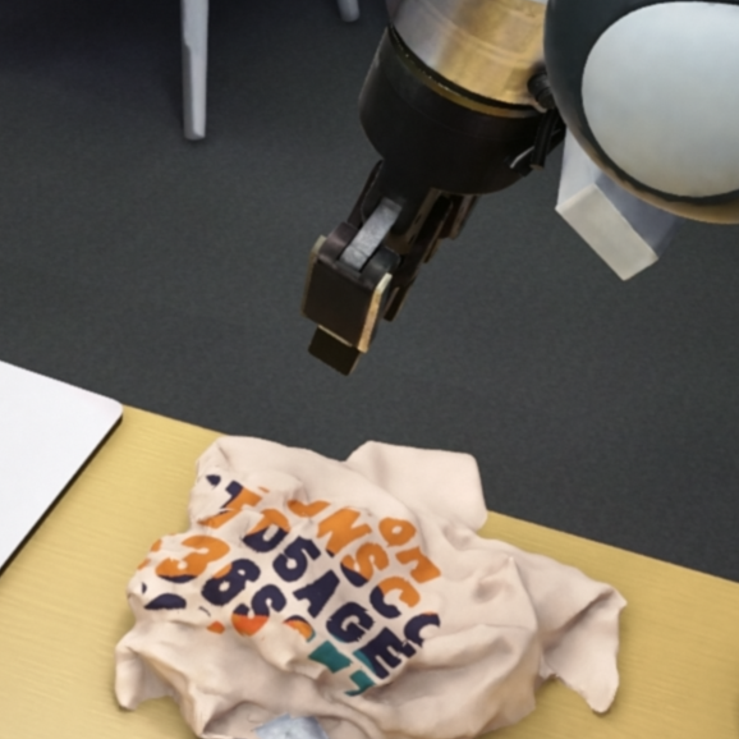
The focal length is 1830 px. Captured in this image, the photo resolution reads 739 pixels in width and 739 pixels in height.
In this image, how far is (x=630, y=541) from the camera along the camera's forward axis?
2.044 meters

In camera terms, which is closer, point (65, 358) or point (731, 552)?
point (731, 552)

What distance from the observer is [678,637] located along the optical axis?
964 millimetres

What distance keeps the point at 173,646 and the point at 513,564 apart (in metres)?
0.178

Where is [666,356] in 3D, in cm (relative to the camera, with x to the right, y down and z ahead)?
(37.2, -1.7, 229.3)

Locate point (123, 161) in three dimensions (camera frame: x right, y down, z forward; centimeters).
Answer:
(-33.9, -28.6, 252.6)

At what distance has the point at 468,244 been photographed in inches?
96.01

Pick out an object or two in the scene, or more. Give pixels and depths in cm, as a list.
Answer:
- peach shirt (396, 632): 90.4 cm
- chair (193, 90): 253.4 cm

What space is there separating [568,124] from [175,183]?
1.966m

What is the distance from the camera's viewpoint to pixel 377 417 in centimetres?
216.9

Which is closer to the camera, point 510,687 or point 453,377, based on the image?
point 510,687

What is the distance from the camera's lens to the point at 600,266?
2.423 m

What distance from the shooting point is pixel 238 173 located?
252.5 cm

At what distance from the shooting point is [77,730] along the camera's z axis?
35.06 inches

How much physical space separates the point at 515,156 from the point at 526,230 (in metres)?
1.787

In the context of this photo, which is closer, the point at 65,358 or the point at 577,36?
the point at 577,36

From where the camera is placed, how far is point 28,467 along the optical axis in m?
1.013

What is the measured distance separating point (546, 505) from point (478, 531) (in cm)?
107.6
